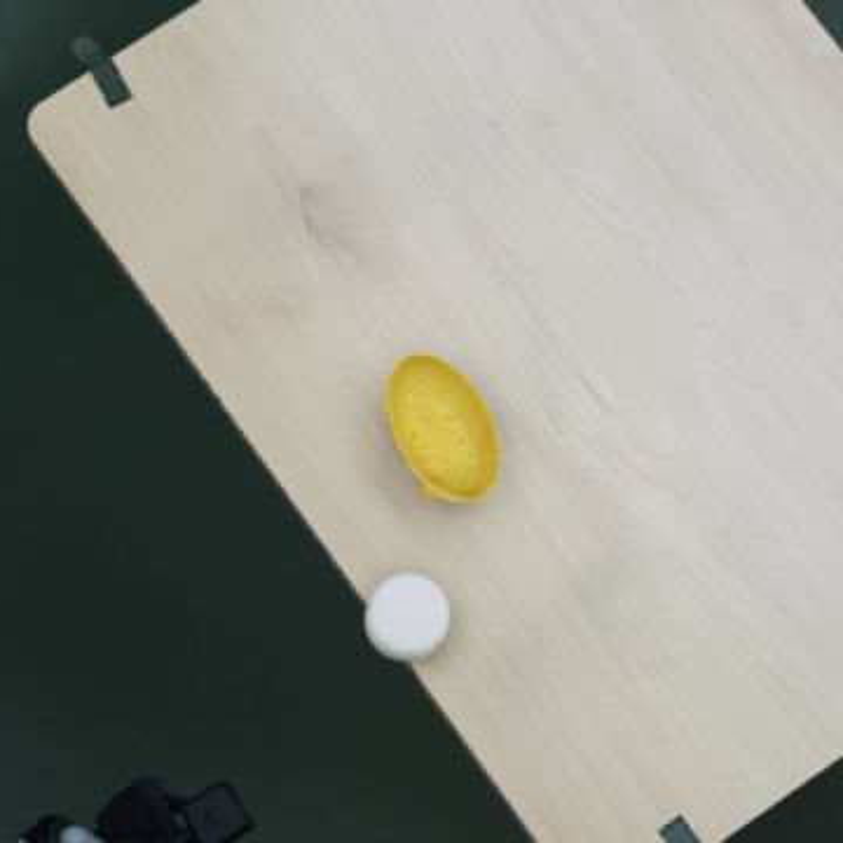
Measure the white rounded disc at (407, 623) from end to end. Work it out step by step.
Actual size ≈ 6.7 cm
Opposite edges: (407, 574), (407, 659)
Size in the image = 659 − 574 = 85 px
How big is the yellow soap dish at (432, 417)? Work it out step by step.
Actual size ≈ 12.5 cm
Opposite edges: (407, 356), (478, 498)
Size in the image = √((478 − 407)² + (498 − 356)²) = 159 px
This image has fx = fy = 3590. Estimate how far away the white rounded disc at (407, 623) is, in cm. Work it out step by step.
Depth = focal length × actual size ÷ size in the image = 3590 × 6.7 ÷ 85 = 283.0 cm
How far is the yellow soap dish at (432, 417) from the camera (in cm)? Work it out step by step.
Depth = focal length × actual size ÷ size in the image = 3590 × 12.5 ÷ 159 = 282.2 cm
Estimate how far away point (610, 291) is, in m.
2.904
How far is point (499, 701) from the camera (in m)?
2.809
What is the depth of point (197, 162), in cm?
292.9
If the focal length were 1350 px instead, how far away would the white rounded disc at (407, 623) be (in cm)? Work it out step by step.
Depth = focal length × actual size ÷ size in the image = 1350 × 6.7 ÷ 85 = 106.4 cm
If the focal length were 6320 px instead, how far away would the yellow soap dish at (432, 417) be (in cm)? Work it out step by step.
Depth = focal length × actual size ÷ size in the image = 6320 × 12.5 ÷ 159 = 496.9 cm
